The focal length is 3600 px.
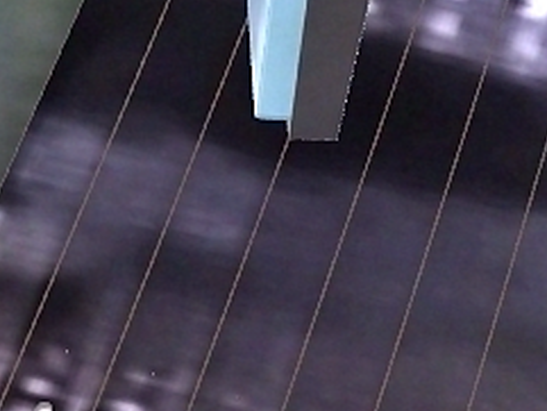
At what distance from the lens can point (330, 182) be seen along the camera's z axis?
1.875 ft

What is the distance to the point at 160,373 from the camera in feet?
1.778

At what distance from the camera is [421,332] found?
552 mm

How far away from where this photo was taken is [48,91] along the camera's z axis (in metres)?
0.579

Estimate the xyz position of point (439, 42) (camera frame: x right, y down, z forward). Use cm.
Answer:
(2.7, -2.7, 59.5)

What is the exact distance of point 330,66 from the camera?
308 mm

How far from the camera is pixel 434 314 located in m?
0.555

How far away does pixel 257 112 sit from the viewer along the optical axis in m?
0.312

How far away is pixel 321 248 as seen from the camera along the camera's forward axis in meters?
0.562

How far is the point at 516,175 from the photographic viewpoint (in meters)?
0.577
